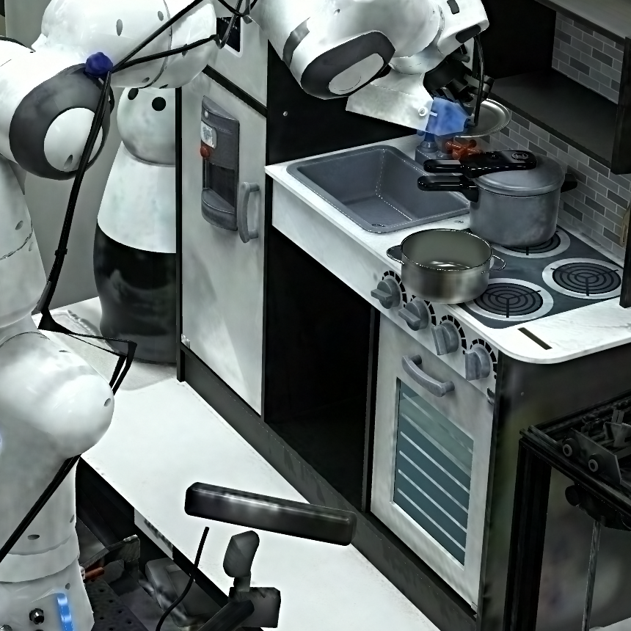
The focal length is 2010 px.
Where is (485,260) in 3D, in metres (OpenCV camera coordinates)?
(0.222, -0.073, 2.634)

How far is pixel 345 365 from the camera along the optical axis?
3206 millimetres

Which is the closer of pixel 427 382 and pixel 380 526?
pixel 427 382

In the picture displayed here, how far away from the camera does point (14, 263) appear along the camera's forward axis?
208.8cm

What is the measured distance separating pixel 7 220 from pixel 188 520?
108.5 centimetres

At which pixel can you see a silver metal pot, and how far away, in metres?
[448,265], 2.675 metres

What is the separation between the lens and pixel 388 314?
2.761 m

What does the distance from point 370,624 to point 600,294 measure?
59.2 cm

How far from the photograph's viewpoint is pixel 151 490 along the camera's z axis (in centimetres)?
313.1

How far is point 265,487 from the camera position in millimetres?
3147

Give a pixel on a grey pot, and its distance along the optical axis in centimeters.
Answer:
(535, 215), 271.8 centimeters

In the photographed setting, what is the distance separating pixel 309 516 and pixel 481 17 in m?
0.678

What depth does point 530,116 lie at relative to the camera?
261.3 cm

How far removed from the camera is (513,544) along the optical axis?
8.134ft

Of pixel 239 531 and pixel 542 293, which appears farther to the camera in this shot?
pixel 239 531

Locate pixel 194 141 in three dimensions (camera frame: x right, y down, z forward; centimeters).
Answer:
(-19.0, -27.3, 316.7)

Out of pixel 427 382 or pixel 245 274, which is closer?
pixel 427 382

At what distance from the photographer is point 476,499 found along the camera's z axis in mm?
2675

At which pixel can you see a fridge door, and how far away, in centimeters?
(224, 345), 324.1 centimeters

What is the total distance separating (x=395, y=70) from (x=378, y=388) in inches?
24.25
